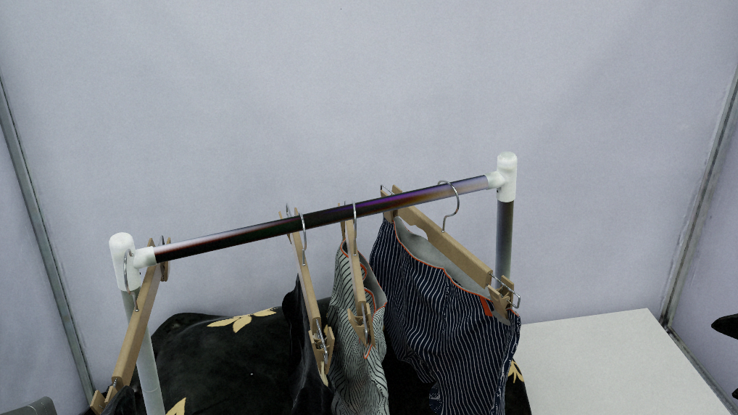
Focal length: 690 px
<question>Is the spot at pixel (391, 68) nearer to the point the photo was taken from than the wooden hanger seen at (361, 325)?</question>
<answer>No</answer>
<question>Would you say the spot at pixel (536, 361) is behind the spot at pixel (121, 156), depth-wise, from the camera's view?</question>
<answer>Yes</answer>
<question>What's the depth to the spot at pixel (42, 257)?</question>
<answer>113.5 centimeters</answer>
<question>Distance of the spot at pixel (164, 397) from the lens?</question>
<answer>109.2 centimeters</answer>
<question>Where along the depth axis is the spot at pixel (622, 30), counting from the camera?</question>
<answer>114.2 centimeters</answer>
<question>Give me the range from the camera to the spot at pixel (187, 98).</question>
<answer>106.1 centimeters</answer>
